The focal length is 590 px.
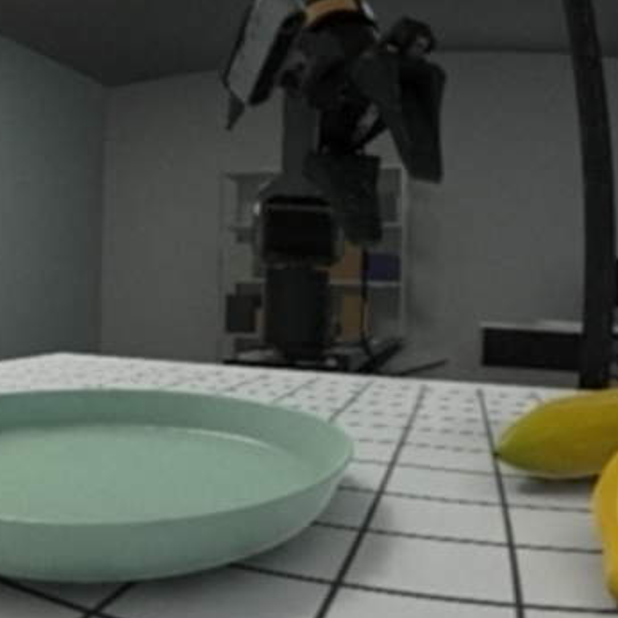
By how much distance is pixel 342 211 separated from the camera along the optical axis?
37.3 centimetres

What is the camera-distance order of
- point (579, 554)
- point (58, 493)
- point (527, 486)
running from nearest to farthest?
point (579, 554)
point (58, 493)
point (527, 486)

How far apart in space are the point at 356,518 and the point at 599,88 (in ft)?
1.897

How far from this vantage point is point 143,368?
546 millimetres

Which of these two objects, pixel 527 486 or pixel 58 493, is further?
pixel 527 486

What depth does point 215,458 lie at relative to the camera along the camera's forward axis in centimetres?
24.1

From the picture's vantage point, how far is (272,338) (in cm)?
60.8

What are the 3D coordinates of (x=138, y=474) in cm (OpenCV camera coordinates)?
(-6.4, 6.3, 21.1)

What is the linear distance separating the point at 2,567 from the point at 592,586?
0.154 meters

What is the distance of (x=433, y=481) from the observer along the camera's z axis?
233 millimetres

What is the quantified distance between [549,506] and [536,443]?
0.027m

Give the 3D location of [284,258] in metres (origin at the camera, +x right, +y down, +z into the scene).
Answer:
(-0.024, -0.052, 0.603)

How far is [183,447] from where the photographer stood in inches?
10.05

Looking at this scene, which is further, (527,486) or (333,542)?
(527,486)

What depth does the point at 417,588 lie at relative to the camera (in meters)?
0.139

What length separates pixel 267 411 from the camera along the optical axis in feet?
0.885

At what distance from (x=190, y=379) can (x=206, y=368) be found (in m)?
0.077
